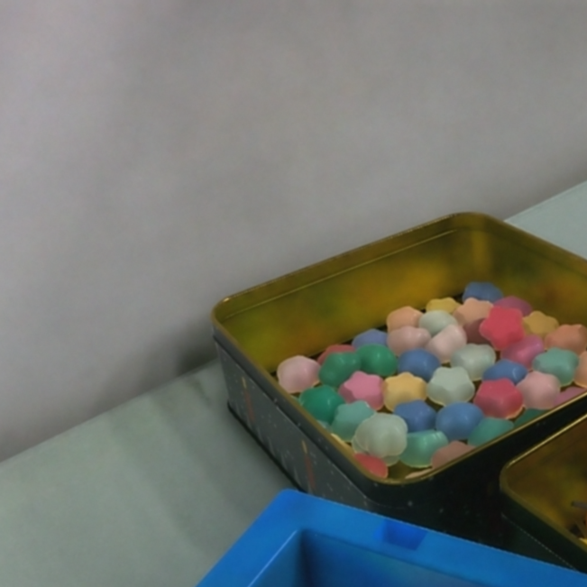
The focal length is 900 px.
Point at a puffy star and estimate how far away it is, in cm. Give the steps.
Pixel: (384, 428)
Edges: (355, 435), (406, 435)
Size in pixels = 406 - 355 = 51 px
Physical size ~ 2.3 cm
Distance from the camera = focal length * physical size / size in pixels = 900 * 2.3 / 51 = 40.6 cm
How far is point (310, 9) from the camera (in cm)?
48.2
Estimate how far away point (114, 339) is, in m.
0.472
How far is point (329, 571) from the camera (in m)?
0.219
